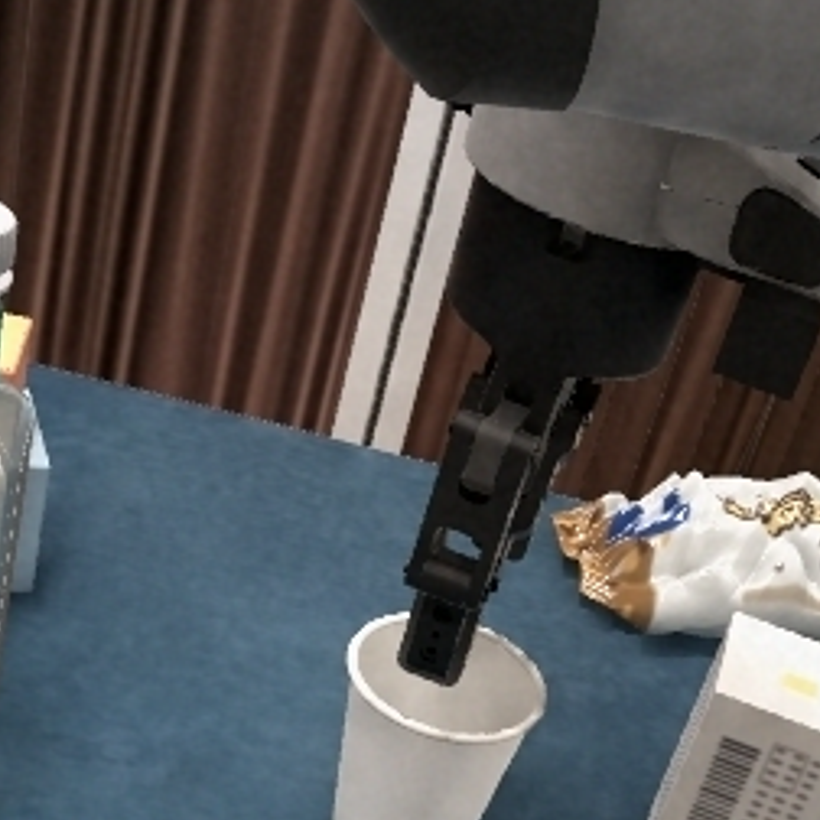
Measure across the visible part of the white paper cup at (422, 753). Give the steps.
Physical size: about 6.3 cm
Edge pixels: (341, 746), (510, 762)
Apparent size = sqrt((510 - 341)^2 + (762 - 746)^2) = 170 px
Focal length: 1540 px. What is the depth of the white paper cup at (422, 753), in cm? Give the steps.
Depth = focal length * physical size / apparent size = 1540 * 6.3 / 170 = 57.1 cm
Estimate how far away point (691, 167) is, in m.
0.431
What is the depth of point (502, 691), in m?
0.603
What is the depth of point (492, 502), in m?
0.456
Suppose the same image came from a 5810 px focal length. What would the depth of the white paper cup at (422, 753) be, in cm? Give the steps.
Depth = focal length * physical size / apparent size = 5810 * 6.3 / 170 = 215.3 cm
